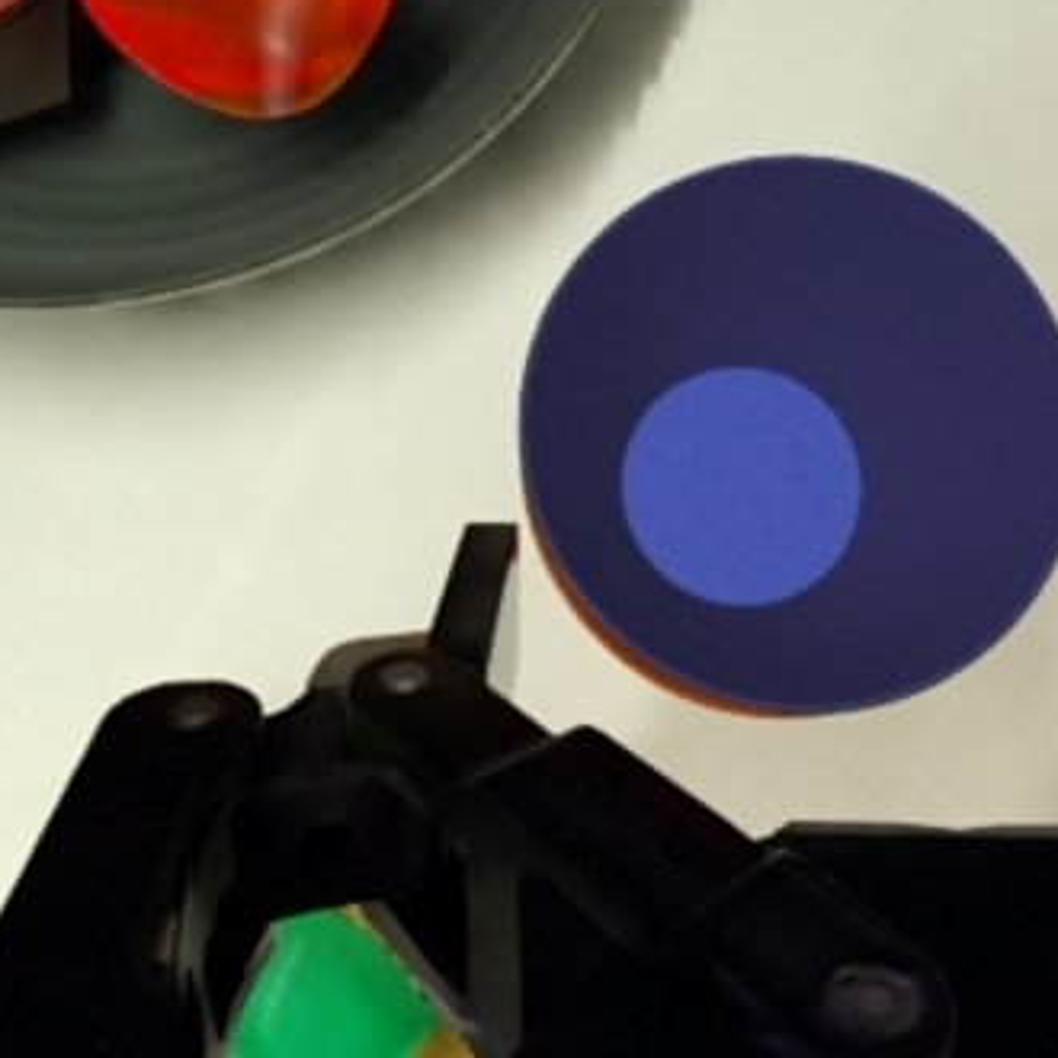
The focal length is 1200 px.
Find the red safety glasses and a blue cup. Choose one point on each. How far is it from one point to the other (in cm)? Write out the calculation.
Red safety glasses: at (242, 4), depth ~ 23.5 cm
Blue cup: at (822, 405), depth ~ 24.3 cm
Difference in the image plane ~ 13.9 cm
Depth difference = 24.3 - 23.5 = 0.8 cm
Distance = sqrt(difference in the image plane**2 + depth difference**2) = sqrt(13.9**2 + 0.8**2) = 13.9 cm
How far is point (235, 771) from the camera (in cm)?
10.3
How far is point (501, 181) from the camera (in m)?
0.27
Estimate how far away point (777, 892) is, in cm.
8.2
